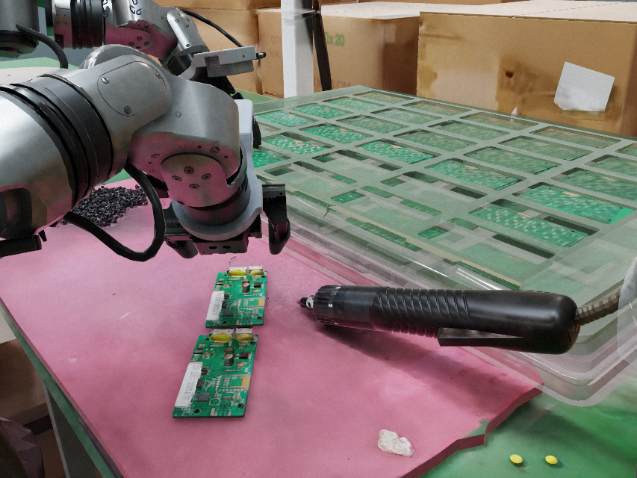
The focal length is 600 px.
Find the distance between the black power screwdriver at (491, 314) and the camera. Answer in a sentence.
The black power screwdriver at (491, 314) has a depth from the camera of 37.2 centimetres.
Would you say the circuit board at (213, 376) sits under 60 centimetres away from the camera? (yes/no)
Yes.
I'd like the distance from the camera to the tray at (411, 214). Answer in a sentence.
From the viewpoint of this photo, the tray at (411, 214) is 57.0 centimetres away.
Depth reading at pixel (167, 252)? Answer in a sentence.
The distance between the camera and pixel (167, 252) comes out to 62.1 centimetres.
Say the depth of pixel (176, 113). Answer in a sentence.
The camera sees pixel (176, 113) at a depth of 32.8 centimetres.
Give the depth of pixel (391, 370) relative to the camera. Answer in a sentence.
Relative to the camera, pixel (391, 370) sits at a depth of 43.1 centimetres.
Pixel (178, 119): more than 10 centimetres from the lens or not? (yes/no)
Yes.
